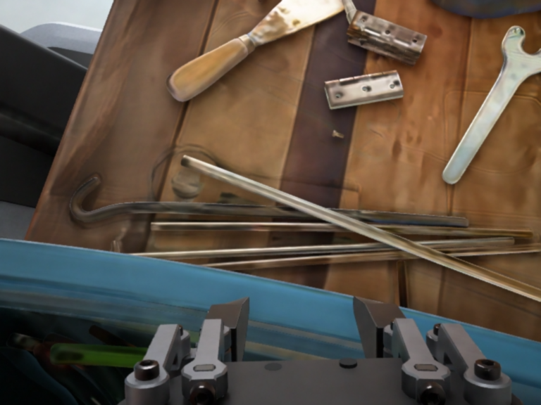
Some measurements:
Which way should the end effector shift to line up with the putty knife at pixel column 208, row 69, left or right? Left, judging by the image.
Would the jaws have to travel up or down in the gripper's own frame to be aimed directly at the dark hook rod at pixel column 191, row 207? For pointing at the dark hook rod at pixel column 191, row 207, the required vertical shift in the gripper frame is up.
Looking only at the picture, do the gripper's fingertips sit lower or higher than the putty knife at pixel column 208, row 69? The gripper's fingertips are lower in the picture.
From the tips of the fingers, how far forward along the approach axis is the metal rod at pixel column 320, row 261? Estimated 0.149m.
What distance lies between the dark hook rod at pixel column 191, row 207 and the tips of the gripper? It's 0.180m.
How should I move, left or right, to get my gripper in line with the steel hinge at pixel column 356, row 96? Should be right.
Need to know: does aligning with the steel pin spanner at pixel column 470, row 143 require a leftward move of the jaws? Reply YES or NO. NO
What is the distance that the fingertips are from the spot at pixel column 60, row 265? It's 0.123m.
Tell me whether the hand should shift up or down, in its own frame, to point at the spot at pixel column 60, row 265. In gripper coordinates, pointing straight at the spot at pixel column 60, row 265 requires the gripper to move up.
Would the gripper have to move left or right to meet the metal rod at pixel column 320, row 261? Hmm, right.
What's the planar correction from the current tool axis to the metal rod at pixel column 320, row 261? To line the gripper up with the metal rod at pixel column 320, row 261 in its own frame, it should move 0.019m to the right and 0.014m down.
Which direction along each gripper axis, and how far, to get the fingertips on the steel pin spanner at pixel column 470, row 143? Go 0.144m to the right, 0.074m up and 0.200m forward.
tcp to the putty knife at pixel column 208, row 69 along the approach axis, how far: 0.202m or so.
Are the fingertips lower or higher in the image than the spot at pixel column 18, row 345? The fingertips are higher in the image.
